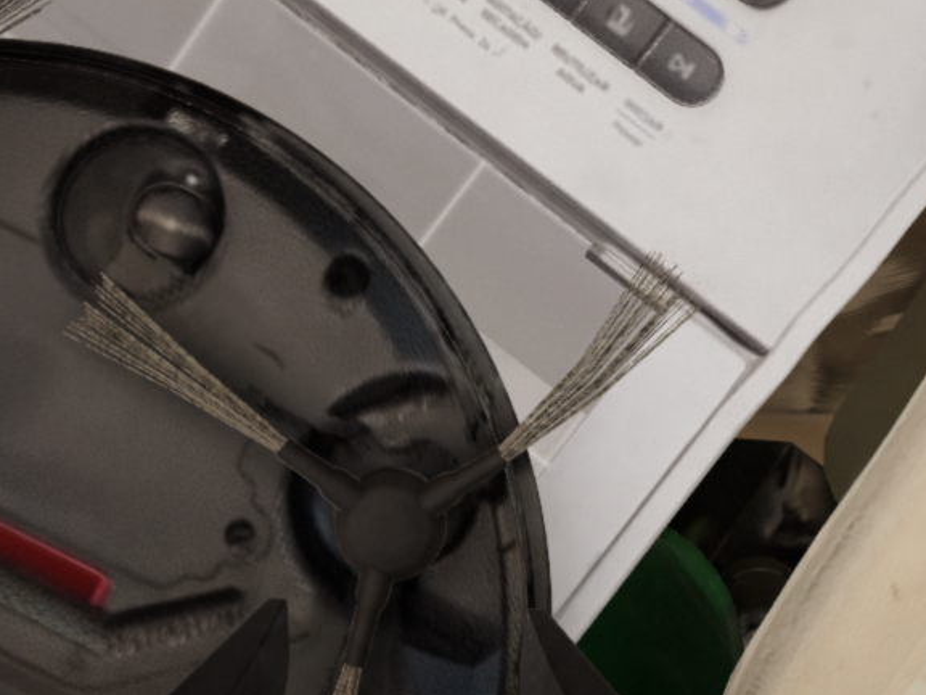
relative position of the point at <883, 143> wrt fingertips in gripper coords
I need it in mm. Right by 152 mm, up by 62 mm, forward by 147 mm
What is the remaining forward travel for the fingers to reach the black side brush at <376, 509> (mm)? 44 mm
Work out how much the end effector should move sideways and vertically to point at the washing machine button at <677, 50>. I need it in mm. Right by 84 mm, up by 91 mm
How far would my fingertips travel in a straight line to get to the point at <274, 586> (mm)? 64 mm
Moving forward 200 mm along where it's aimed, does the hand stay short of the washing machine button at <677, 50>? Write 1 for yes and 0 for no. 0
The black side brush at <376, 509>, left or right of the fingertips, and how much (mm)? Left by 8 mm
